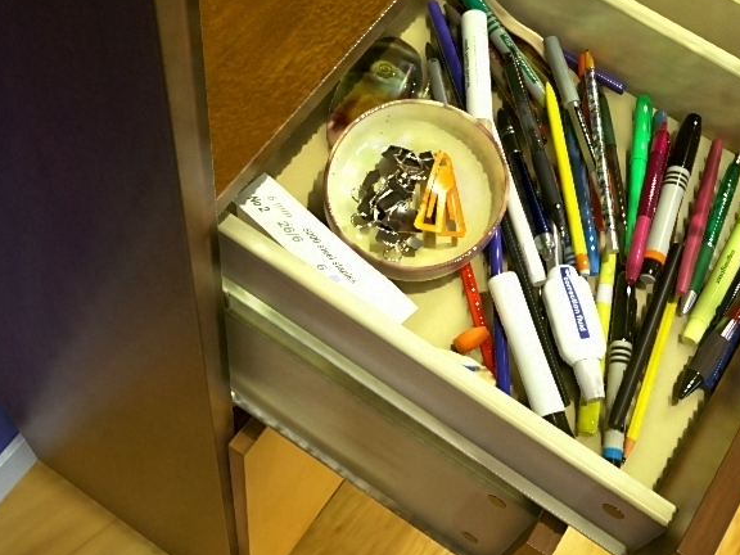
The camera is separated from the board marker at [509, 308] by 624 millimetres.
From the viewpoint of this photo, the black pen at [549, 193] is 671 millimetres away.
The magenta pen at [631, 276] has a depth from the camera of 641 millimetres.
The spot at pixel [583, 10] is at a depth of 705 millimetres.
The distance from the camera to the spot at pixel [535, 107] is 729 millimetres.
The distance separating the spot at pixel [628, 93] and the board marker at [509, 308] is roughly 215 millimetres.
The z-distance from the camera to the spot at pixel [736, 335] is 654 millimetres.
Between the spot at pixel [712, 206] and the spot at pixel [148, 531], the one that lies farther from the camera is the spot at pixel [148, 531].
